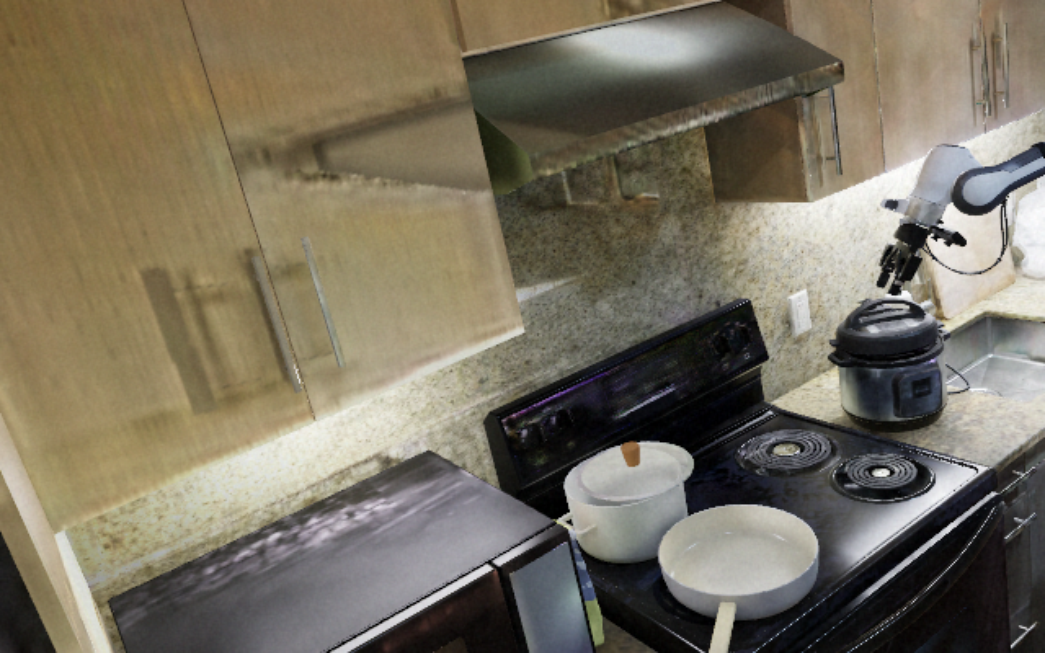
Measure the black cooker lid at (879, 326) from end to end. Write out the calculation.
Actual span ≈ 23.6 cm
Endpoints: (838, 326), (943, 326)
Apparent span = 943 - 838 = 105 px
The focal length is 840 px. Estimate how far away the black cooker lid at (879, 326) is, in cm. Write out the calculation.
Depth = focal length * actual span / apparent span = 840 * 23.6 / 105 = 188.8 cm
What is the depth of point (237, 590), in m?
1.32
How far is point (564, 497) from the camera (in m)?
1.84
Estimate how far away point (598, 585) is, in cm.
158.0
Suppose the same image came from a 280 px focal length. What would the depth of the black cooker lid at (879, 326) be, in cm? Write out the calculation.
Depth = focal length * actual span / apparent span = 280 * 23.6 / 105 = 62.9 cm
